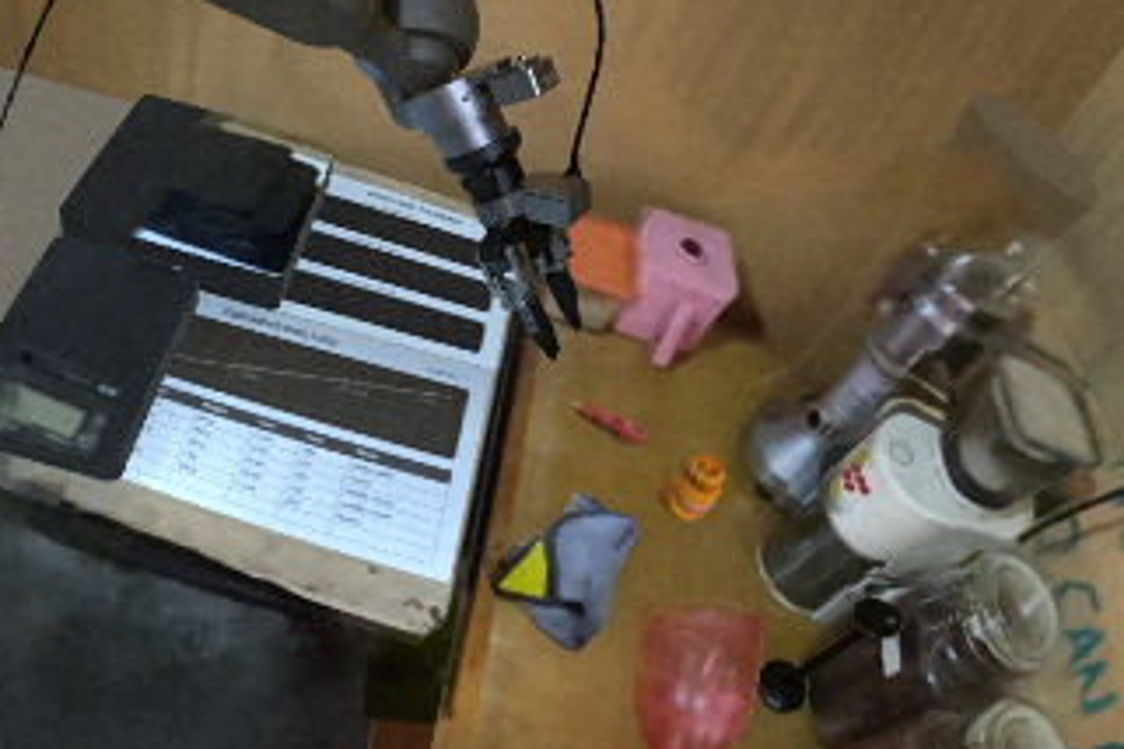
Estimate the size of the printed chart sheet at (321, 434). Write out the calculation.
Physical size ≈ 26.1 cm
Edge pixels: (159, 388), (468, 476)
Size in pixels = √((468 - 159)² + (476 - 388)²) = 321 px
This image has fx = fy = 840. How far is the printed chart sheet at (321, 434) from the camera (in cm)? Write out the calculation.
Depth = focal length · physical size / size in pixels = 840 · 26.1 / 321 = 68.3 cm
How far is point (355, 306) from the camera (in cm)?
75.0
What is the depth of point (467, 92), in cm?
63.2
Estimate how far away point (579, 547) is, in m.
0.649
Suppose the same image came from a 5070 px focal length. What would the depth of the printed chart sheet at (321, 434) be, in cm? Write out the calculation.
Depth = focal length · physical size / size in pixels = 5070 · 26.1 / 321 = 412.2 cm
